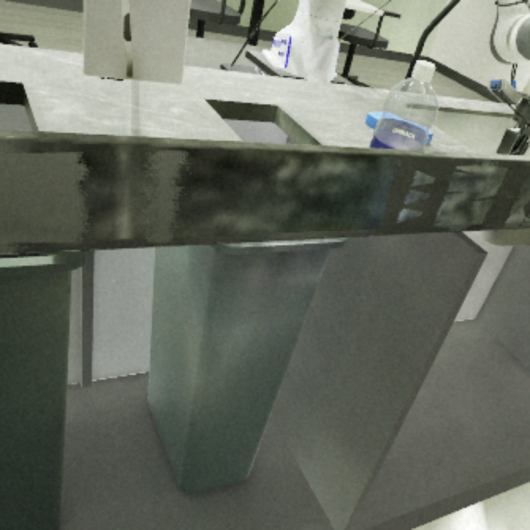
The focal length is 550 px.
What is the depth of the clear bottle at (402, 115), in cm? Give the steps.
Real size ≈ 6.0 cm
Opposite edges: (383, 108), (431, 126)
Size in pixels = √((431 − 383)² + (126 − 108)²) = 51 px
Depth = focal length × real size ÷ size in pixels = 550 × 6.0 ÷ 51 = 64.7 cm
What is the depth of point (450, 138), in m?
1.06
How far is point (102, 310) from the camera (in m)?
1.25
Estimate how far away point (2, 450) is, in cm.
83.8
